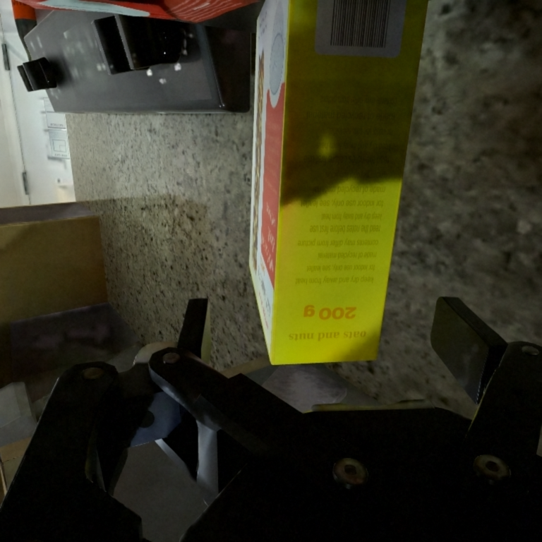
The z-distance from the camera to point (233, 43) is 36 centimeters.
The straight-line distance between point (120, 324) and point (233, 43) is 83 centimeters.
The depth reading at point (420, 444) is 9 centimeters.
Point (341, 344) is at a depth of 19 centimeters.
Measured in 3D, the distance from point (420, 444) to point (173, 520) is 23 centimeters.
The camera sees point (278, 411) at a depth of 9 centimeters.
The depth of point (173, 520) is 26 centimeters.
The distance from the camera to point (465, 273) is 29 centimeters.
